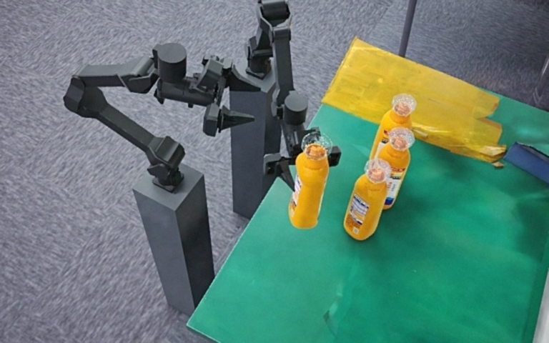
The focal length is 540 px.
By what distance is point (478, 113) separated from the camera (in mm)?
1812

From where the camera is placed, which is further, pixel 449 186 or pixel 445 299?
pixel 449 186

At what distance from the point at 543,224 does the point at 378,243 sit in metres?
0.502

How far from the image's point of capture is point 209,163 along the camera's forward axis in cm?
255.3

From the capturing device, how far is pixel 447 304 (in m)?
1.413

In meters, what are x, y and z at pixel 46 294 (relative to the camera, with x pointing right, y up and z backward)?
(-0.910, -0.490, -2.146)

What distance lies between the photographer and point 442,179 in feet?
5.411

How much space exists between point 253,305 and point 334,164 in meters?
0.419

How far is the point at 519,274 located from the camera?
1.475 metres

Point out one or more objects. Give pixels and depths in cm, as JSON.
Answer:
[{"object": "yellow sheet", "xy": [444, 116], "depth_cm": 179.8}, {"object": "dark blue folded stand", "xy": [537, 168], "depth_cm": 166.6}, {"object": "clear bottle cap", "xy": [403, 100], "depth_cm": 142.3}]

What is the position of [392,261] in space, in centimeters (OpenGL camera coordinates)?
(32.4, -24.7, -148.0)

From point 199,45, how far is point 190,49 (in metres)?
0.058

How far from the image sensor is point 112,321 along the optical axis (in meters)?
2.094

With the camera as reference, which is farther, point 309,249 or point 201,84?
point 309,249

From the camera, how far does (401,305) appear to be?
4.614 feet

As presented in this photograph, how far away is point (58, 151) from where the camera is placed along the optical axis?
8.386 ft

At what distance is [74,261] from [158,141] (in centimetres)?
112.3

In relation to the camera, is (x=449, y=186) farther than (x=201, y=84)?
Yes
